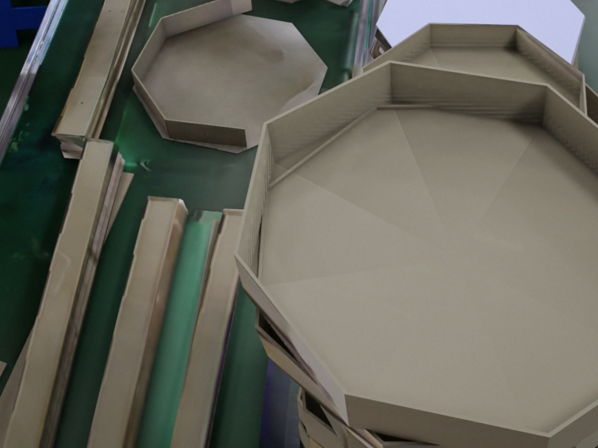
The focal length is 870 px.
Q1. Determine the distance from the point at [539, 428] to the point at [132, 93]. [m] Answer in JSON.
A1. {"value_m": 1.18}

Q2. What depth would a depth sensor at the camera report for the point at [118, 234] (m)? Answer in JSON.
A2. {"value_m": 1.48}

Q3. what's the real distance the stacked cardboard tray at [469, 307] to the point at [118, 424]
[m] Answer in JSON.
A3. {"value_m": 0.69}

Q4. Estimate the distance from the camera to the point at [266, 62]. [m] Answer in JSON.
A4. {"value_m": 1.69}

Q5. Checking: how far is the stacked cardboard tray at [469, 307] from my camera right now (m)? Answer in JSON.
A5. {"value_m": 0.72}

Q6. The point at [531, 335] — depth (m)? Answer in JSON.
A6. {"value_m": 0.71}

